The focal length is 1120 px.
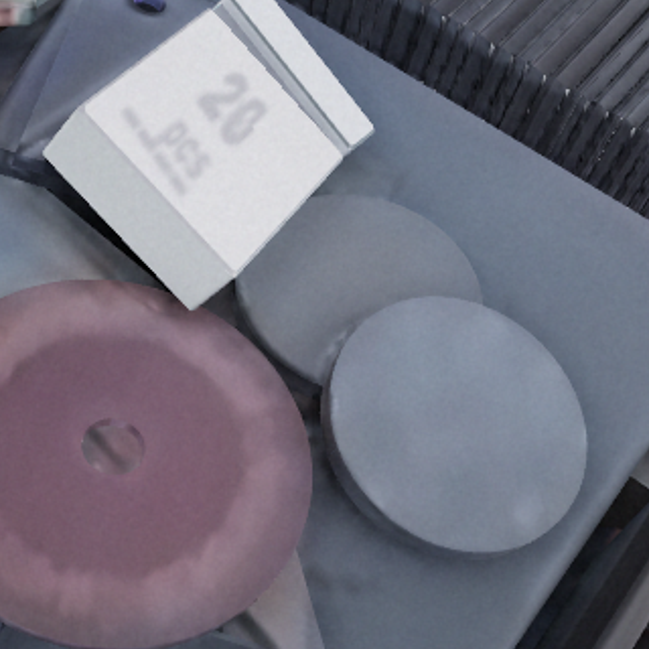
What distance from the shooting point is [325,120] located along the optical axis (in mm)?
343

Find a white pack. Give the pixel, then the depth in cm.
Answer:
(173, 185), 29.4 cm

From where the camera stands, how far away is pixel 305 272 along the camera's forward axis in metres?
0.338

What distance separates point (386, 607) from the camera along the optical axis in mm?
290

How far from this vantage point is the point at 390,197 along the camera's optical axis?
0.374 metres

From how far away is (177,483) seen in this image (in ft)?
0.925

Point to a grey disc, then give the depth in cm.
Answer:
(439, 443), 30.4 cm

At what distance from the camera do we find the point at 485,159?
0.392m

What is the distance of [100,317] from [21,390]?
3.3cm

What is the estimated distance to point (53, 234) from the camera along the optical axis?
32.0cm

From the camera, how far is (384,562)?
0.297m

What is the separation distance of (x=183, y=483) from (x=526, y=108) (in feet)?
0.727

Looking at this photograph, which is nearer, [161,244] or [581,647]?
[161,244]

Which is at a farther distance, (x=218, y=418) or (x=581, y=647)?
(x=581, y=647)

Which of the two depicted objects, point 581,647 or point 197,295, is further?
point 581,647

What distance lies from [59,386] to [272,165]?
8.8 cm

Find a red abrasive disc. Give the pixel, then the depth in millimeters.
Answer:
[203, 532], 277 millimeters

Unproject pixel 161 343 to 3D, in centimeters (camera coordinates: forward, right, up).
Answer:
(30.5, -4.5, -0.5)

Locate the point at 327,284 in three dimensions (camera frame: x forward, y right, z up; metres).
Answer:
(0.337, 0.001, 0.012)

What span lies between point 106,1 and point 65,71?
40 millimetres
